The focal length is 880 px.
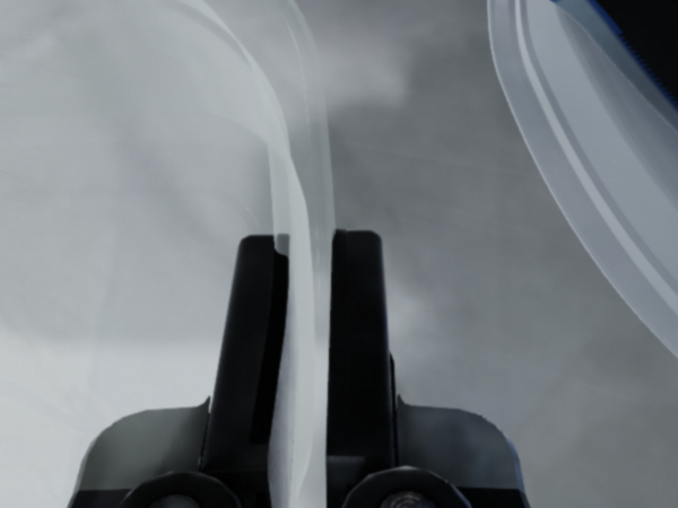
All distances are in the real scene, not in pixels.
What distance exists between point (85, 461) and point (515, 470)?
42 mm

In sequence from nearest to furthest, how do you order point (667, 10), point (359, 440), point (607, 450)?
point (359, 440) → point (667, 10) → point (607, 450)

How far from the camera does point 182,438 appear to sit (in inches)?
3.45

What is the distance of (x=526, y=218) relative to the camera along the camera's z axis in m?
0.22

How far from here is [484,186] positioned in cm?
21.7

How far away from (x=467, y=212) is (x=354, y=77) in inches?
1.72

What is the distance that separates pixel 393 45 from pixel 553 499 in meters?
0.13

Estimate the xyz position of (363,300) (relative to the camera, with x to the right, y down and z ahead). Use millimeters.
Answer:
(3, 5, 98)

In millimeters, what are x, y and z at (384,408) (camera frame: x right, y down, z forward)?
(4, 15, 87)

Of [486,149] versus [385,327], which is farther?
[486,149]

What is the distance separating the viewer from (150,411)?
0.09 m

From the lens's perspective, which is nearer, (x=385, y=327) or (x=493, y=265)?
(x=385, y=327)

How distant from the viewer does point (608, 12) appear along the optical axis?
166 mm

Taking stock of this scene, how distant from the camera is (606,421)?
0.773 feet

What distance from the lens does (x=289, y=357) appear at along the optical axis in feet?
0.34

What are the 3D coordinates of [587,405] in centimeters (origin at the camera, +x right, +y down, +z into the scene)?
(6.6, 4.1, 23.5)

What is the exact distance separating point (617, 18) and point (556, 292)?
80mm

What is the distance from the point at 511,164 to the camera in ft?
0.70

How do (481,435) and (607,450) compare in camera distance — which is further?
(607,450)

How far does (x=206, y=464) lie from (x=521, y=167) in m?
0.15

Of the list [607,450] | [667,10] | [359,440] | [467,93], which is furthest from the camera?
[607,450]

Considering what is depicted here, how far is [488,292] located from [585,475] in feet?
0.20

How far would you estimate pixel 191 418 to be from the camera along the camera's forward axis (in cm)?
9.0
